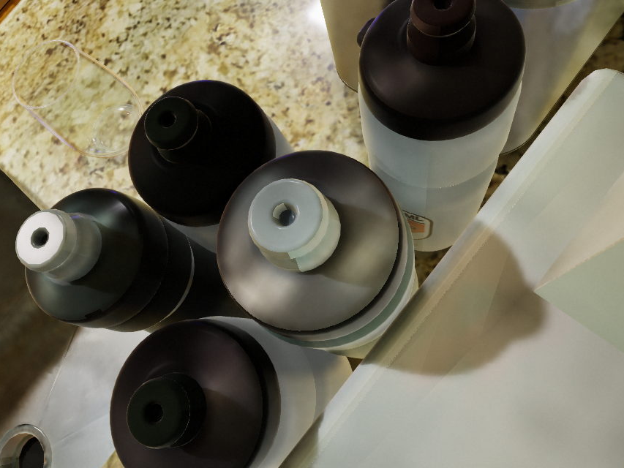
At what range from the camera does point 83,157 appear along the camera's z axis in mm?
482

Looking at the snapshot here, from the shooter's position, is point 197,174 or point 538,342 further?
point 197,174

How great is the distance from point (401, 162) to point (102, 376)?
24.77 inches

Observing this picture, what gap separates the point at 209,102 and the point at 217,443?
13.4cm

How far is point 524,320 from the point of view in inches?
6.46

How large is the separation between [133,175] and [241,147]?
51mm

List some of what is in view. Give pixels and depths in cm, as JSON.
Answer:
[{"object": "drinking glass", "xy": [58, 66], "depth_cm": 42.1}]

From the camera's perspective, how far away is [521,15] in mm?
221

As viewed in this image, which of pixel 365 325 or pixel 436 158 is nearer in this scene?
pixel 365 325

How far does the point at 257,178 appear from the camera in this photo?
155mm

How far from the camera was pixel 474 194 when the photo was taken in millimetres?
259

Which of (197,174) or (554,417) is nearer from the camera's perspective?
(554,417)

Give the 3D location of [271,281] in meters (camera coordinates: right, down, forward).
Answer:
(-0.013, 0.015, 0.141)

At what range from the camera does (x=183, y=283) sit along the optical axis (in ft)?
0.788

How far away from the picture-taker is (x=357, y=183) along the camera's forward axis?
14.6 centimetres

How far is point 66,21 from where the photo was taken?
1.773 feet

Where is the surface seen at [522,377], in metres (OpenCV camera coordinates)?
(0.073, 0.050, 0.160)

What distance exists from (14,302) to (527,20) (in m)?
0.783
